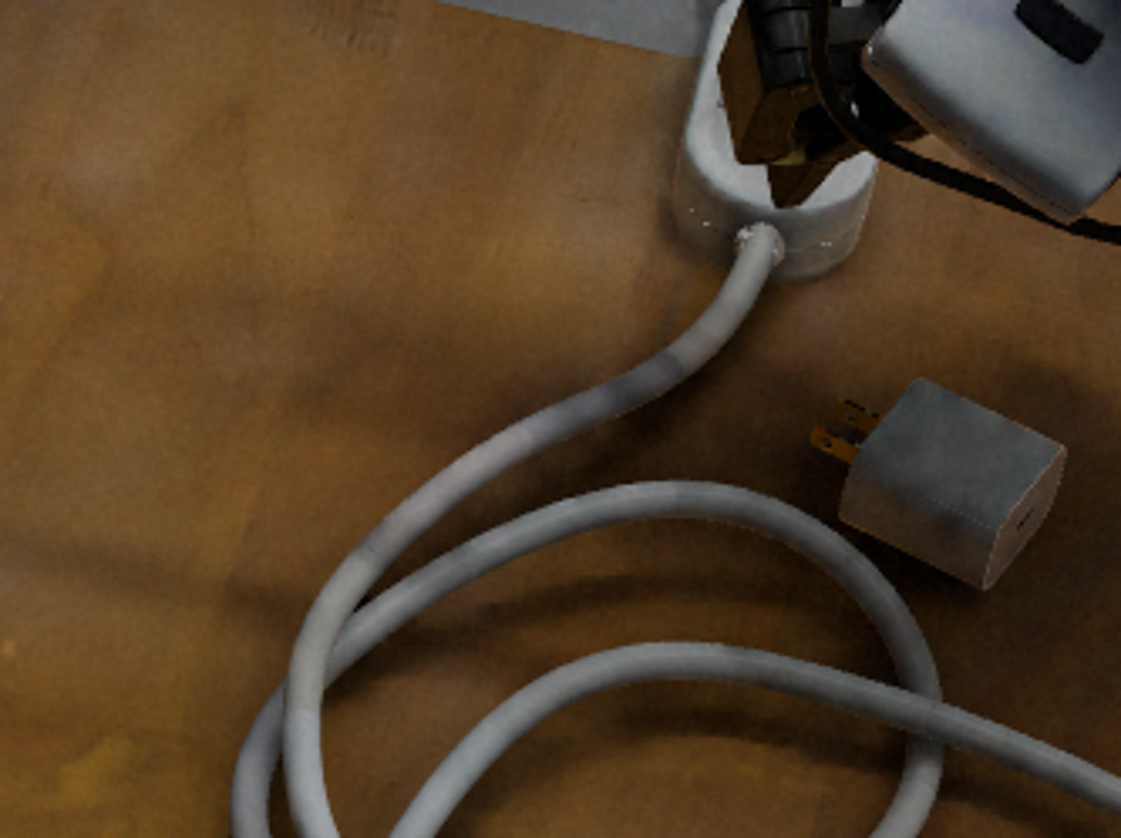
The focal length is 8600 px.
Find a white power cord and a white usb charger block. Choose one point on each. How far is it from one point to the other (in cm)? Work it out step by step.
White power cord: pixel (324, 654), depth ≈ 206.1 cm
White usb charger block: pixel (967, 506), depth ≈ 213.1 cm
Gap across the image ≈ 16.1 cm
Depth gap = 213.1 − 206.1 = 7.0 cm
Distance = √(gap across the image² + depth gap²) = √(16.1² + 7.0²) = 17.6 cm
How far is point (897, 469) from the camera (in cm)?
213.7
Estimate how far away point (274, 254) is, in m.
2.20
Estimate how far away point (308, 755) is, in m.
2.03
